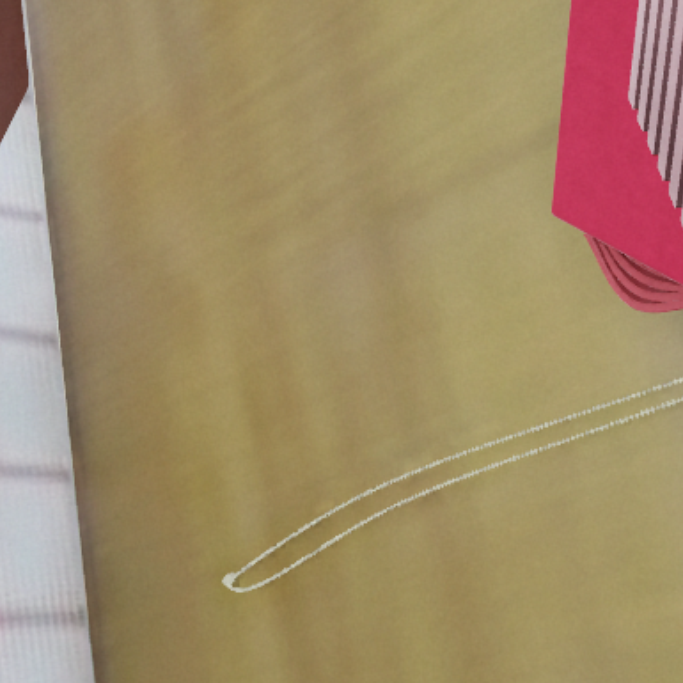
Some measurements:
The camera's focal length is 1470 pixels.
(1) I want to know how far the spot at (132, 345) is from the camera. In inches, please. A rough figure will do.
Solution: 16 in
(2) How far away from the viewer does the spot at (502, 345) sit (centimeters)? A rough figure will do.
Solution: 31 cm
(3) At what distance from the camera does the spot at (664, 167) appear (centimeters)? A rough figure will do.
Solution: 10 cm
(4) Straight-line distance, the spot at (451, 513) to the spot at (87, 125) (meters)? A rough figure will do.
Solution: 0.18 m
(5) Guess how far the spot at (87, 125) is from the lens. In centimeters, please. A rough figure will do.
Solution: 43 cm
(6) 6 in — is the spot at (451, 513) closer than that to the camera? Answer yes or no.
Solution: no
